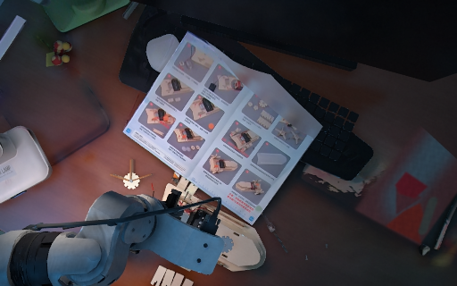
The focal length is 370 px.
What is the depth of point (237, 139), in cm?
63.6
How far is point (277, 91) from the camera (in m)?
0.62
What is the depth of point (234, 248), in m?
0.63
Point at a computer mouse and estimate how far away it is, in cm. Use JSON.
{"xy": [157, 58], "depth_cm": 62.8}
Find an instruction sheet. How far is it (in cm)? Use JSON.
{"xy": [236, 160], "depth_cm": 64.1}
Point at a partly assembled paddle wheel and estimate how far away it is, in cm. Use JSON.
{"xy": [130, 178], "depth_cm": 64.2}
